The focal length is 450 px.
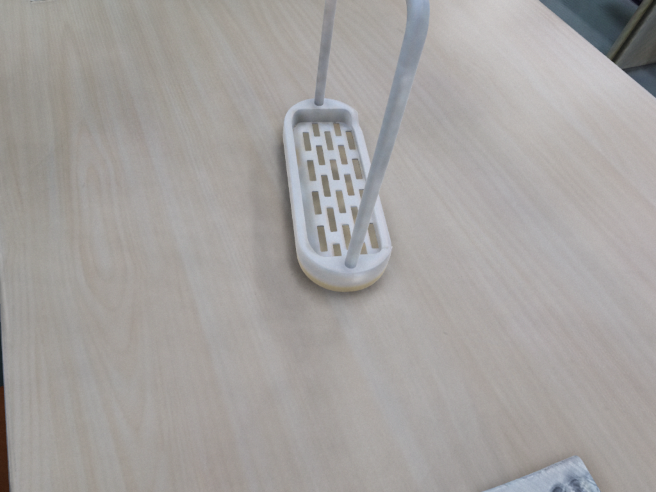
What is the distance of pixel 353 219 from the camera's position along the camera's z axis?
0.336 m

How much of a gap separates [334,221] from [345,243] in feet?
0.067

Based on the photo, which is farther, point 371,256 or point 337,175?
point 337,175

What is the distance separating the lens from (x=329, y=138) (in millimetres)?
383

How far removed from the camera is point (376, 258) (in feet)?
0.950

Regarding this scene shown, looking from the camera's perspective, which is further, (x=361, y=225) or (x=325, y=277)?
(x=325, y=277)

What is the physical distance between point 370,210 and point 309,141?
0.531 ft

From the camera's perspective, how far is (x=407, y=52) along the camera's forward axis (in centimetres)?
16.2

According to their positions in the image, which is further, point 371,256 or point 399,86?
point 371,256

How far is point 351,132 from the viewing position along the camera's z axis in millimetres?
375

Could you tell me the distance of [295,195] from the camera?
31.3cm

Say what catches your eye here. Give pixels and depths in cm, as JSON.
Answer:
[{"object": "small white towel rack", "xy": [331, 143], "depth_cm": 37.9}]

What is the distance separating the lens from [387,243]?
0.309 m

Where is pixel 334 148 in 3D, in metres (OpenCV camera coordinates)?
(0.005, -0.078, 0.362)

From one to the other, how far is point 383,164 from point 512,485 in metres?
0.184

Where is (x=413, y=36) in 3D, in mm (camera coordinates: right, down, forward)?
(30, -73, 157)

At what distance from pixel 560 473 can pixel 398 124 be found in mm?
208

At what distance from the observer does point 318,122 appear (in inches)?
14.83
